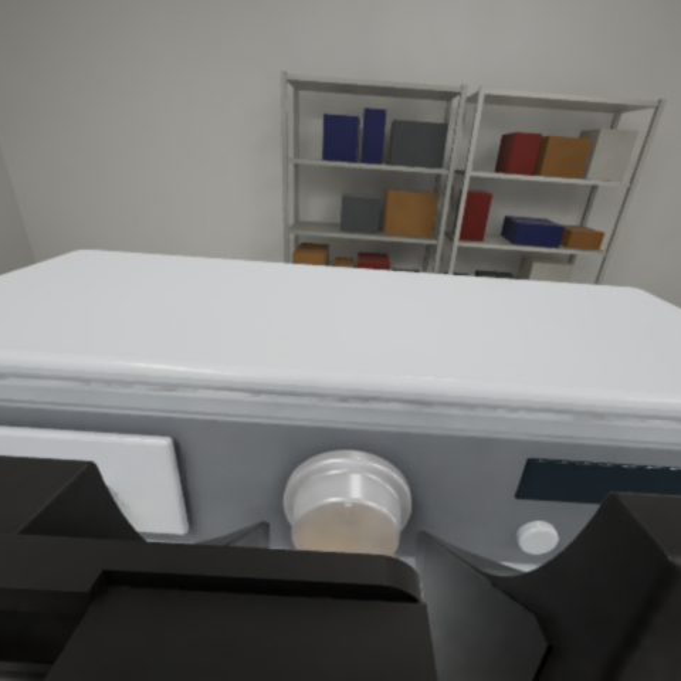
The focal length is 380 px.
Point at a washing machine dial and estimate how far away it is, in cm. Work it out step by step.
Location: (325, 485)
Edges: (283, 497), (411, 505)
Apparent size = √((411 - 283)² + (505 - 497)²) = 128 px
True size ≈ 4.8 cm
Depth = focal length · true size / apparent size = 380 · 4.8 / 128 = 14.2 cm
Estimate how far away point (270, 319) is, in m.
0.168
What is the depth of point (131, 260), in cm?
23.7
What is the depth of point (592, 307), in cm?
21.3
